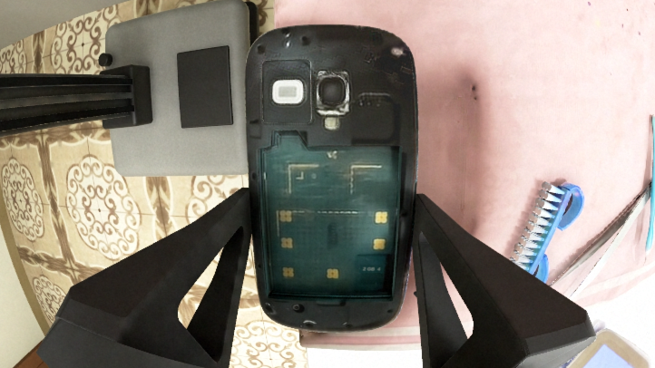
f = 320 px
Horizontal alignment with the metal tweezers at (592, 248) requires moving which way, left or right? right
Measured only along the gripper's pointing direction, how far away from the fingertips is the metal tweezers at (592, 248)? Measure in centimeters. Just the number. 0.6
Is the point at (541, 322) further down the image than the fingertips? yes
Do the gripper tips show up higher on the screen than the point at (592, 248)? yes
